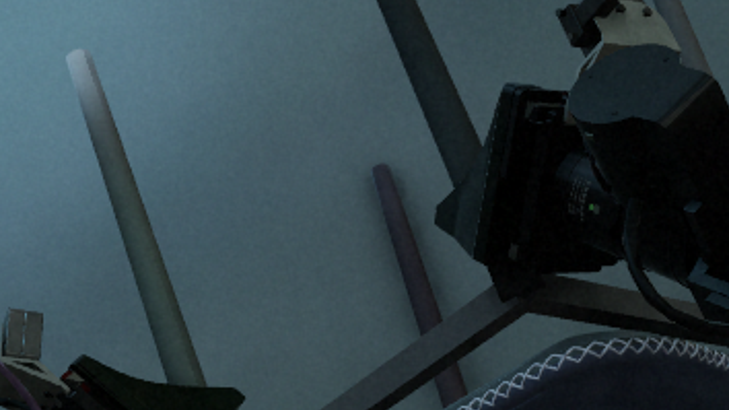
Operator: Which one is less deep in the scene, pixel column 633, row 357 or pixel column 709, row 58?
Robot: Pixel column 633, row 357.
Operator: What's the depth to pixel column 592, row 50?
Robot: Roughly 0.76 m.
Operator: Does pixel column 3, row 190 appear deeper in the image than pixel column 705, row 231?
Robot: yes
Operator: How far does the camera sit from pixel column 353, row 73?
Robot: I'd say 1.44 m.
